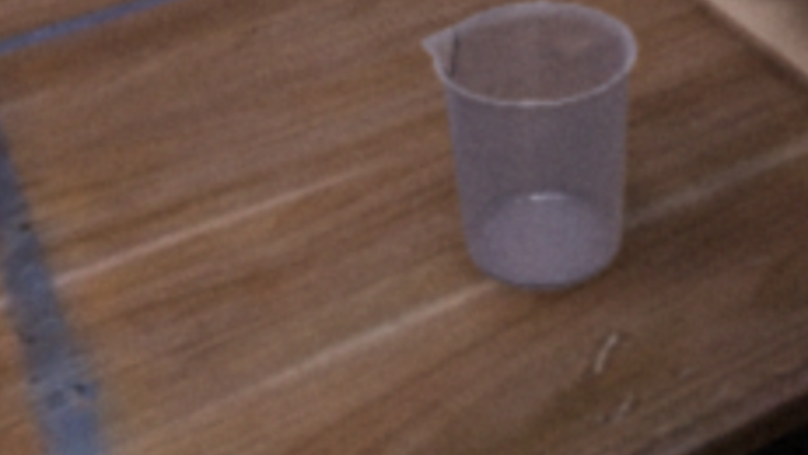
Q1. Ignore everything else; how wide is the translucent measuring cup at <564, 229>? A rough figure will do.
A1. I'd estimate 0.07 meters.

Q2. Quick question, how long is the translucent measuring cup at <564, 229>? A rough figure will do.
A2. around 0.11 meters

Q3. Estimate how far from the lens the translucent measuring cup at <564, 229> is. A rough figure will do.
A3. Approximately 0.40 meters.

